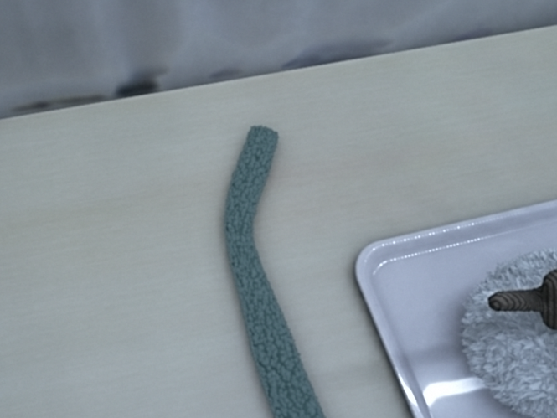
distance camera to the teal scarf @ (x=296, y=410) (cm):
37.5
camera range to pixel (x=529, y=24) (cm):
70.1
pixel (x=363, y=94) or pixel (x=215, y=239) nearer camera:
pixel (x=215, y=239)
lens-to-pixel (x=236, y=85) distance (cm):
54.2
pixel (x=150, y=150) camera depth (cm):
48.7
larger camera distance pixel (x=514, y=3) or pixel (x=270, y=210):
pixel (x=514, y=3)
